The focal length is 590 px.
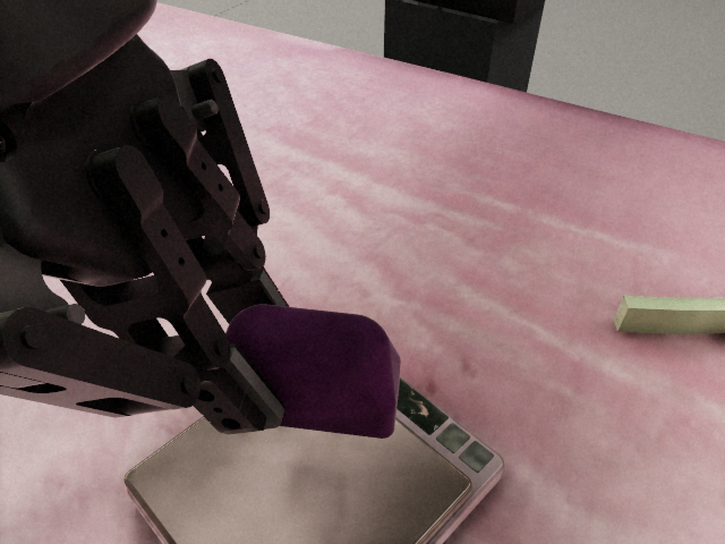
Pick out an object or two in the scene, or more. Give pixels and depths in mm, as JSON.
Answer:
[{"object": "purple block", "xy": [325, 382], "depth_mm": 193}]

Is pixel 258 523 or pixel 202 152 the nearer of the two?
pixel 202 152

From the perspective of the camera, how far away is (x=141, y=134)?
0.525ft

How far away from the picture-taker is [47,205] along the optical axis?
0.128 meters

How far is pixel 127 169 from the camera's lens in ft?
0.463

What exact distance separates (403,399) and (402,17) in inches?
21.54

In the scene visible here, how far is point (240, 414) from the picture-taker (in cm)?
18.7

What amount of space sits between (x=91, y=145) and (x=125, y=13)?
3.4 cm

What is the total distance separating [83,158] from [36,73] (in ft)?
0.096

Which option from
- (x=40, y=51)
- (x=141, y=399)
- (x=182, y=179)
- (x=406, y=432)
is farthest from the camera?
(x=406, y=432)

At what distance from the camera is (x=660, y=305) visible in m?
0.292

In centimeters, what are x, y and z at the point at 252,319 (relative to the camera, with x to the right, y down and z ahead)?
(-3.7, 1.6, 19.6)

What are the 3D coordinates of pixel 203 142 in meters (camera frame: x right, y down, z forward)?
(-0.056, -0.045, 0.206)

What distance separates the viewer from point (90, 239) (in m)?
0.137

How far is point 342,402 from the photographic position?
199mm

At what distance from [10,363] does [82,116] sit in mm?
63

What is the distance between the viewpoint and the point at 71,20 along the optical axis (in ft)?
0.377

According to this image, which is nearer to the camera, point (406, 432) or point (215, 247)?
point (215, 247)
